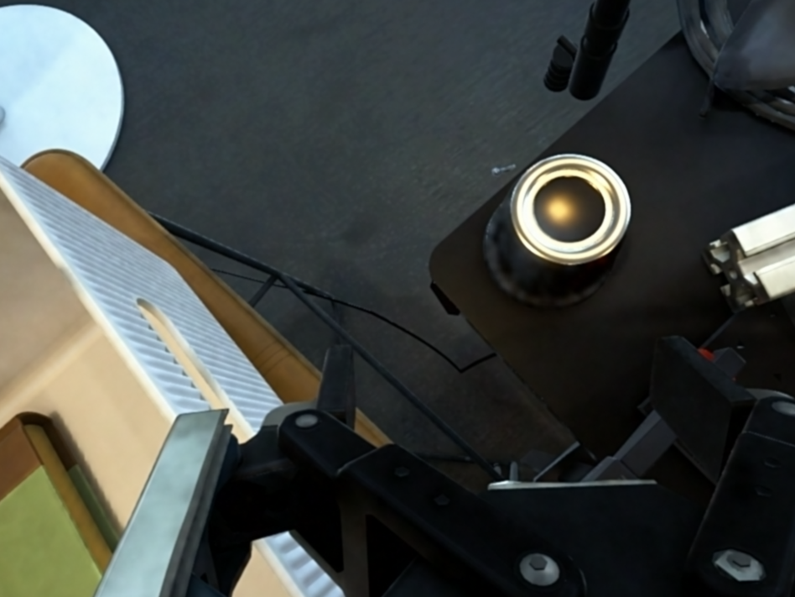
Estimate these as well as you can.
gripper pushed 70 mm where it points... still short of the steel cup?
Yes
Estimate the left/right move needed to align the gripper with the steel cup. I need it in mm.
right 47
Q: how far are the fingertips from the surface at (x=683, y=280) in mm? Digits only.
205
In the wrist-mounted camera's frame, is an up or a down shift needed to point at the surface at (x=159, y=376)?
down
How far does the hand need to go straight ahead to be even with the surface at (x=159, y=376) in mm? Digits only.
24
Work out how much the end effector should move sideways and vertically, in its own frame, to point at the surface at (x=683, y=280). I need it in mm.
right 137; down 28
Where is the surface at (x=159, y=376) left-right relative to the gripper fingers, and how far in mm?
left 116
